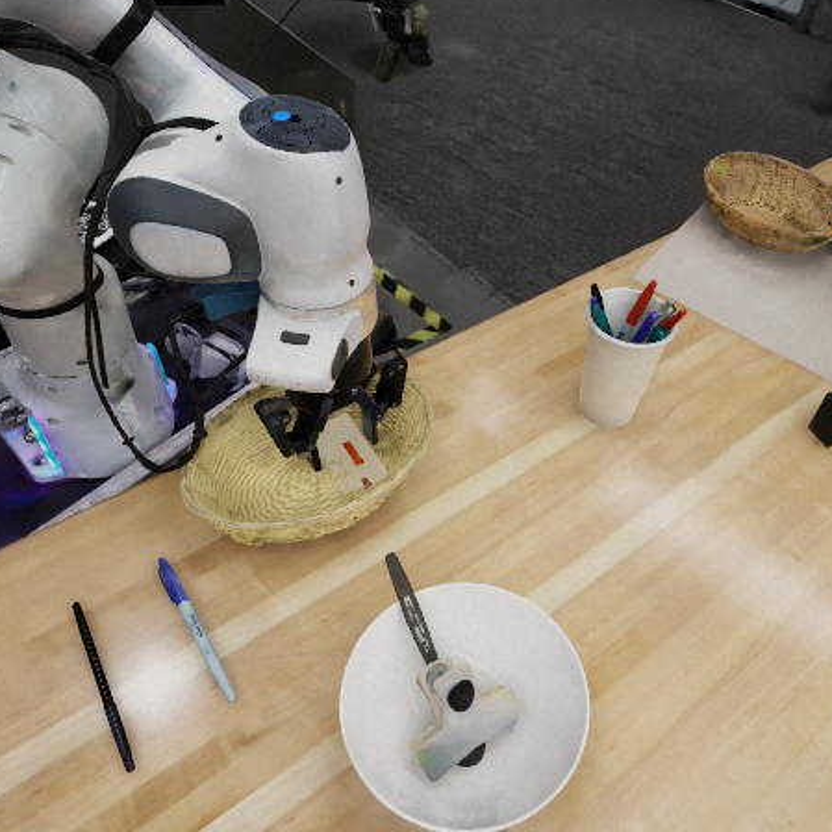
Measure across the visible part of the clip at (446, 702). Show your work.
Physical span ~ 6.6 cm
Opposite edges: (422, 669), (478, 744)
Span in the image = sqrt((478 - 422)**2 + (744 - 669)**2) = 94 px
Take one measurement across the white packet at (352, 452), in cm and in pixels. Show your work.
Physical span ~ 4.7 cm
Opposite edges: (328, 468), (367, 443)
Span in the image = sqrt((367 - 328)**2 + (468 - 443)**2) = 46 px
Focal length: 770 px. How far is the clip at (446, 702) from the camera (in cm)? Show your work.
Depth = focal length * physical span / span in the image = 770 * 6.6 / 94 = 54.1 cm
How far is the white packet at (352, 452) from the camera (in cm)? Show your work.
Depth = focal length * physical span / span in the image = 770 * 4.7 / 46 = 78.7 cm
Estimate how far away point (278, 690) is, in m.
0.605
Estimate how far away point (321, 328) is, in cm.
57.7
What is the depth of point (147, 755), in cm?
56.3
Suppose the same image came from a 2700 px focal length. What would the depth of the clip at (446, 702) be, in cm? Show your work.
Depth = focal length * physical span / span in the image = 2700 * 6.6 / 94 = 189.6 cm
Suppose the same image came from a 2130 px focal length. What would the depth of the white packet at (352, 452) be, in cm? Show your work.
Depth = focal length * physical span / span in the image = 2130 * 4.7 / 46 = 217.6 cm
